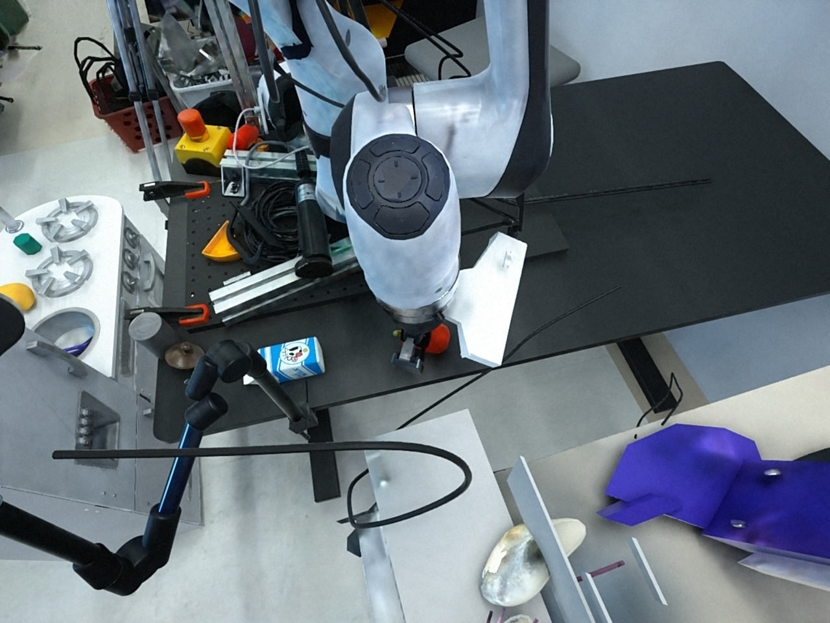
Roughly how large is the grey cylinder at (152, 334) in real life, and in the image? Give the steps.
Physical size ≈ 5.8 cm
Endpoints: (136, 317), (167, 349)
Size in the image = √((167 - 136)² + (349 - 317)²) = 45 px
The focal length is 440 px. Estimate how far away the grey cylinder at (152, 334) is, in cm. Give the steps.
Depth = focal length × physical size / size in the image = 440 × 5.8 / 45 = 56.7 cm
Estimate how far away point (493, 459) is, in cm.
124.3
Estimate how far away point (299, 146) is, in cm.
80.9
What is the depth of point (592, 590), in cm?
27.6
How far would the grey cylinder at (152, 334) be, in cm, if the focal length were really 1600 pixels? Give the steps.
Depth = focal length × physical size / size in the image = 1600 × 5.8 / 45 = 206.2 cm
